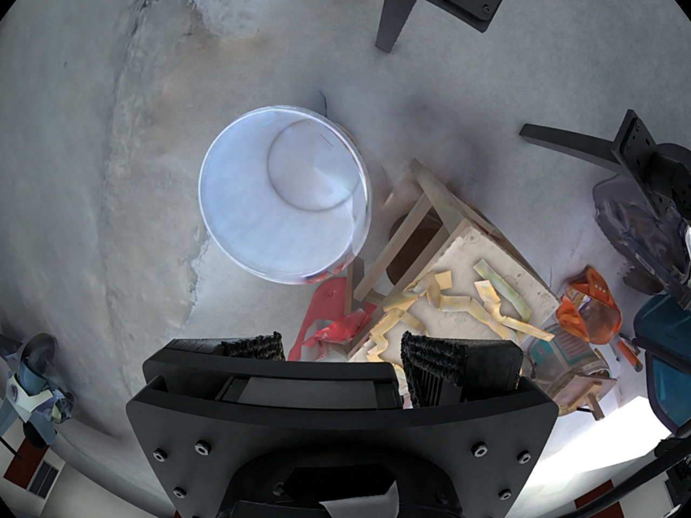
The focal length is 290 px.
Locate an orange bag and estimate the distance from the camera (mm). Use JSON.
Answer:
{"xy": [580, 302], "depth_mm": 916}

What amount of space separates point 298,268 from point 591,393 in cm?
114.1

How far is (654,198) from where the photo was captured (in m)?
0.27

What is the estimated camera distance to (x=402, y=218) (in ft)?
2.59

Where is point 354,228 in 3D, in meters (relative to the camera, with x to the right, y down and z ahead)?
(0.017, -0.060, 0.564)

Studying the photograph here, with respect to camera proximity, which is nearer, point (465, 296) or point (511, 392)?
point (511, 392)

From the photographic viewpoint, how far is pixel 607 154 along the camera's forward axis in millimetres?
347

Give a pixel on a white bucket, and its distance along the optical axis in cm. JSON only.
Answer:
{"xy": [284, 209], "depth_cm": 77.2}

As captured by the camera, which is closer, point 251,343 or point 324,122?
point 251,343

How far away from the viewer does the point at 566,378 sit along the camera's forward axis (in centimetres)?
77.4

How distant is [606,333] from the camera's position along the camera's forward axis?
0.74 meters

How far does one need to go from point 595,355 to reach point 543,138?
0.86m

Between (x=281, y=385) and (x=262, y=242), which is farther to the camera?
(x=262, y=242)

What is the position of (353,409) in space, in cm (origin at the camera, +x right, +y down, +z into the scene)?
(0.2, 3.0, 5.3)

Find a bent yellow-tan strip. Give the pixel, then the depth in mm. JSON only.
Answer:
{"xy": [400, 298], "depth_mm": 391}

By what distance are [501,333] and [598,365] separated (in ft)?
2.60

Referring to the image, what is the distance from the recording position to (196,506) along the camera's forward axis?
0.174 ft

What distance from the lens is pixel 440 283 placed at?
38.3 centimetres

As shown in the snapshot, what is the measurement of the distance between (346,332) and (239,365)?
461 mm

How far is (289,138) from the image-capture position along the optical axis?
0.72 metres
